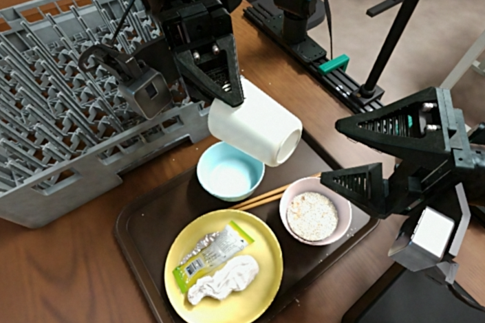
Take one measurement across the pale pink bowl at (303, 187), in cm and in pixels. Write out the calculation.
Real size ≈ 11.8 cm
Edges: (285, 190), (341, 235)
Apparent size = √((341 - 285)² + (235 - 190)²) = 72 px
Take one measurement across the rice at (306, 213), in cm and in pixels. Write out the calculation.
Real size ≈ 8.9 cm
Edges: (289, 205), (334, 228)
Apparent size = √((334 - 289)² + (228 - 205)²) = 51 px
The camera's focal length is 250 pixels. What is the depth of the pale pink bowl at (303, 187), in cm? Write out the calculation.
Depth = focal length · real size / apparent size = 250 · 11.8 / 72 = 41.0 cm
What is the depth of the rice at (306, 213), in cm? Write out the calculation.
Depth = focal length · real size / apparent size = 250 · 8.9 / 51 = 43.6 cm
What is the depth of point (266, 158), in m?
0.258
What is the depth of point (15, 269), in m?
0.403
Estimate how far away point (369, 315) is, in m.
0.346
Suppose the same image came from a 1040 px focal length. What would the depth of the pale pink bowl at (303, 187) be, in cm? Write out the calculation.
Depth = focal length · real size / apparent size = 1040 · 11.8 / 72 = 170.4 cm
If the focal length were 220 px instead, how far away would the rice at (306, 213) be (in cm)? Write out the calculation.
Depth = focal length · real size / apparent size = 220 · 8.9 / 51 = 38.4 cm
